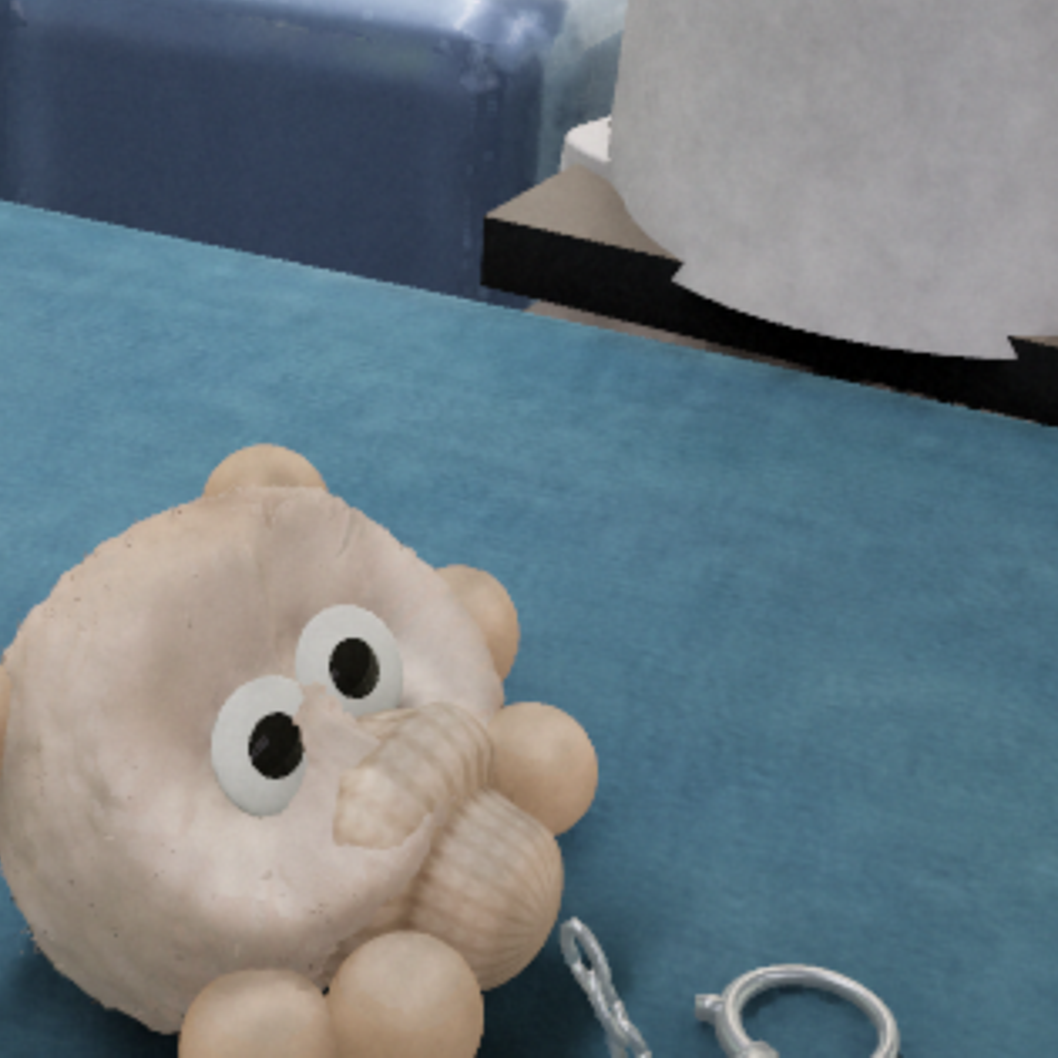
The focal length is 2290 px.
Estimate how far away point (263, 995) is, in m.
0.25
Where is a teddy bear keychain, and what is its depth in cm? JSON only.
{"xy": [219, 838], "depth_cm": 25.9}
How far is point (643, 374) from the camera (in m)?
0.47
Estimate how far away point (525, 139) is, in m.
0.67
